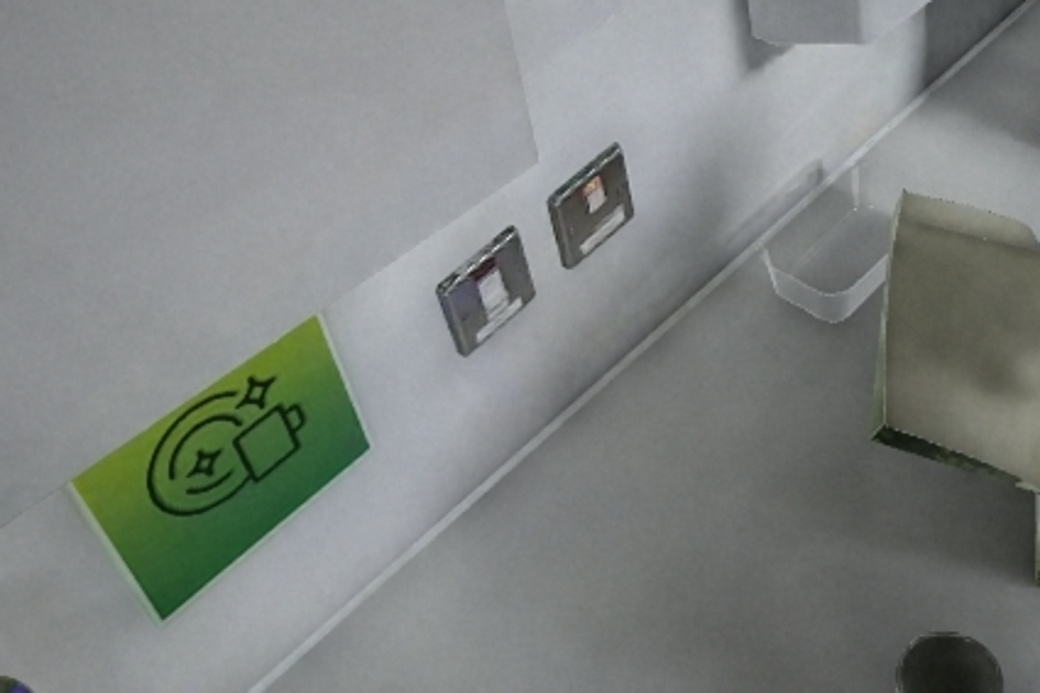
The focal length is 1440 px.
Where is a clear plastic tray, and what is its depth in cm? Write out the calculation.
Location: (816, 260)
Edge pixels: (783, 298), (907, 174)
Size in the image = √((907 - 783)² + (298 - 174)²) = 175 px
Physical size ≈ 18.0 cm
Distance from the camera = focal length · physical size / size in the image = 1440 · 18.0 / 175 = 148.1 cm
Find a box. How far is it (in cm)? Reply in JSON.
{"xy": [970, 407], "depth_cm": 110.1}
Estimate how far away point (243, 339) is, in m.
0.560
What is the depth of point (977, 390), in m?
1.115
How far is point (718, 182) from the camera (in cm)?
136.7
